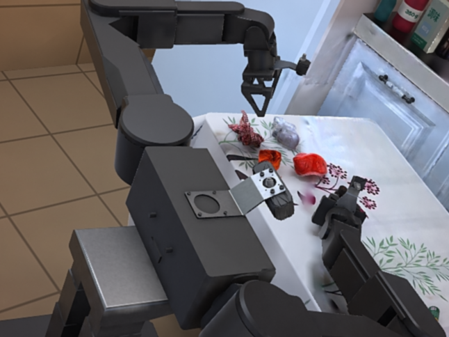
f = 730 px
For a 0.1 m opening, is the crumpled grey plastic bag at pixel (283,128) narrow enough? yes
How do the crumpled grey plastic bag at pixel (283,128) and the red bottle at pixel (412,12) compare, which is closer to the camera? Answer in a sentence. Measured from the camera, the closer of the crumpled grey plastic bag at pixel (283,128) and the red bottle at pixel (412,12) is the crumpled grey plastic bag.
